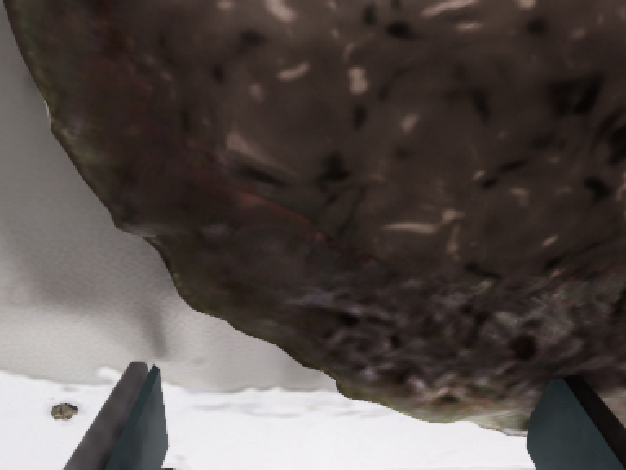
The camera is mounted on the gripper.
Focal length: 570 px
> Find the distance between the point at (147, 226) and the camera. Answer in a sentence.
The picture puts the point at (147, 226) at a depth of 8.7 cm.
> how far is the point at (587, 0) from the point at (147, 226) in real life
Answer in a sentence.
From the point at (147, 226) to the point at (587, 0) it is 6.5 cm.
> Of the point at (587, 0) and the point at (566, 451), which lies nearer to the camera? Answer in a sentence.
Of the point at (587, 0) and the point at (566, 451), nearest the camera position is the point at (587, 0).
